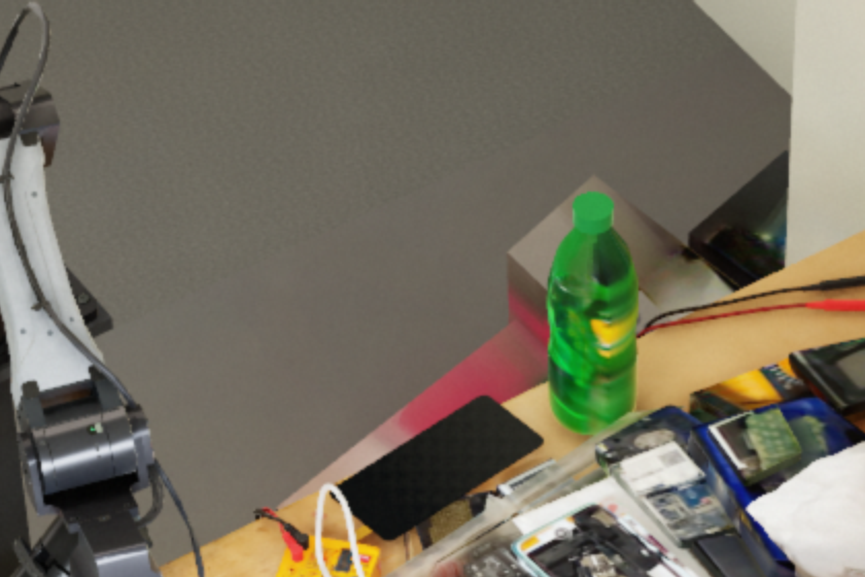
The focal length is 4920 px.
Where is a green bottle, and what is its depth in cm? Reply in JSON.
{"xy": [592, 338], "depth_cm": 362.5}
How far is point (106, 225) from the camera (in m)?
4.961
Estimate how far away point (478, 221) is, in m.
4.940
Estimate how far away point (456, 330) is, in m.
4.837
